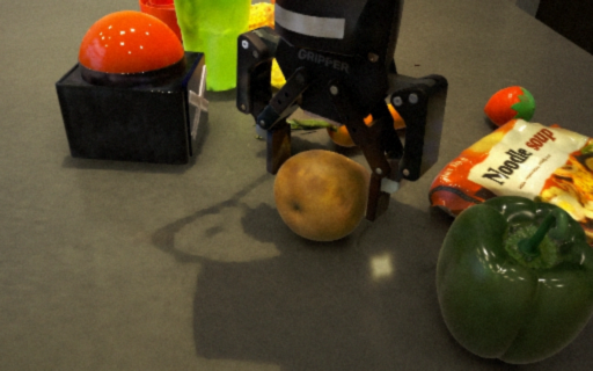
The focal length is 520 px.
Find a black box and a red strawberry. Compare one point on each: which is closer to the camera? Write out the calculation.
Black box: pixel (161, 101), depth ≈ 42.9 cm
Red strawberry: pixel (505, 100), depth ≈ 52.5 cm
Comparison: 42.9 < 52.5
Closer: black box
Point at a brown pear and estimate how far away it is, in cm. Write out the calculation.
Pixel: (309, 197)
Edges: (312, 239), (327, 150)
Apparent size = sqrt((327 - 312)^2 + (239 - 150)^2) = 90 px
Real size ≈ 6.4 cm
Depth = focal length * real size / apparent size = 520 * 6.4 / 90 = 37.0 cm
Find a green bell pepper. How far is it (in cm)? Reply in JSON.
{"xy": [487, 264], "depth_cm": 26.0}
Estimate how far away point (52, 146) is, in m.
0.48
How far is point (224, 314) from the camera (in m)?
0.33
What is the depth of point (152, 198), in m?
0.42
